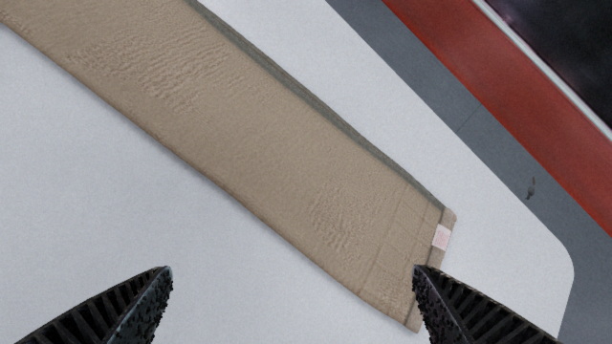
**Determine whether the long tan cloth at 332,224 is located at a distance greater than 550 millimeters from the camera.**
No.

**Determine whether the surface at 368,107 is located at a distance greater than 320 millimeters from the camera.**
Yes.

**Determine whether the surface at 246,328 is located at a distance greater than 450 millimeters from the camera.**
No.

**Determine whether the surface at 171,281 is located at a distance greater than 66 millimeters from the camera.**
Yes.

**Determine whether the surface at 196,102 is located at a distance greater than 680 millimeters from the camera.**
No.

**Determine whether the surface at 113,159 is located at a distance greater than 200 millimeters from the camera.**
Yes.

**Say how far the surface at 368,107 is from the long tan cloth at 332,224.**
173 millimeters.

